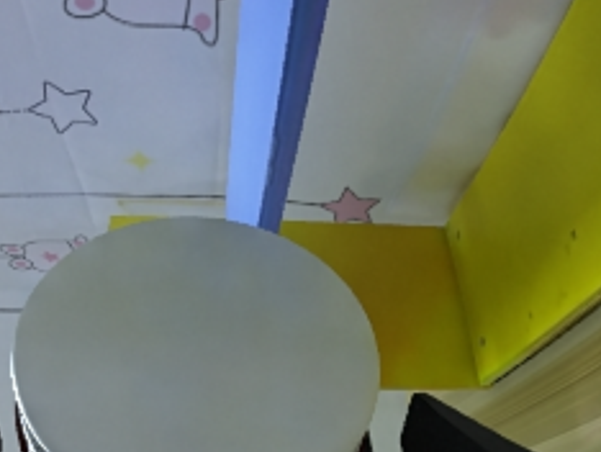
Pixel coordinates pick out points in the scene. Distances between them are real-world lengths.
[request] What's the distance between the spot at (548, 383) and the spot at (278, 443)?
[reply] About 0.481 m.
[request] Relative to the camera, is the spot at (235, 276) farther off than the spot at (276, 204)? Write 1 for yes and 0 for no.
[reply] 0
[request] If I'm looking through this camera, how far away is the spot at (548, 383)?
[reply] About 0.474 m.
